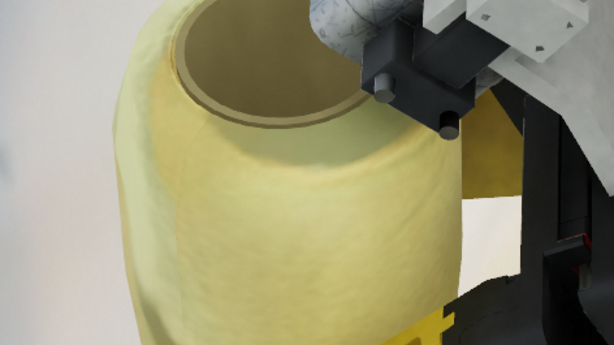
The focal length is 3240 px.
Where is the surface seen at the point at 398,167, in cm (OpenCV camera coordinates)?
(1.9, -0.1, 68.1)

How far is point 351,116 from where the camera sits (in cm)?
67.7

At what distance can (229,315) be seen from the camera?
27.49 inches

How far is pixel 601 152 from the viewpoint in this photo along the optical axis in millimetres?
669

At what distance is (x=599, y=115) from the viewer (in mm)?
666

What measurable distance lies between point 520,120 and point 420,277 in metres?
0.067

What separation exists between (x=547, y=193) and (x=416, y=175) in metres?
0.028

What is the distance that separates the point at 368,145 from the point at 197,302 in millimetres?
56

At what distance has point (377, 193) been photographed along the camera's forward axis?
68.0 cm

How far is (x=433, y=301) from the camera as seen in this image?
0.716 metres

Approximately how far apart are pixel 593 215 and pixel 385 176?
0.044 meters

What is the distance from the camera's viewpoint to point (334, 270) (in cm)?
68.7

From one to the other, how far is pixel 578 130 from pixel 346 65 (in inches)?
2.80

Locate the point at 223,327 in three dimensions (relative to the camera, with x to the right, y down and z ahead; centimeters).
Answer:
(-1.8, 3.4, 70.2)

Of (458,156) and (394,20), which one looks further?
(458,156)

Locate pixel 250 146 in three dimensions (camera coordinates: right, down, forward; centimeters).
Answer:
(-1.2, -0.5, 67.4)

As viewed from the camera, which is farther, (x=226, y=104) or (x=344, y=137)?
(x=226, y=104)

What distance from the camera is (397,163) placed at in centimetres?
68.0

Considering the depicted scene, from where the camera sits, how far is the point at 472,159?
76.7 cm

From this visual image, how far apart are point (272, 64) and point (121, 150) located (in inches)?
1.79
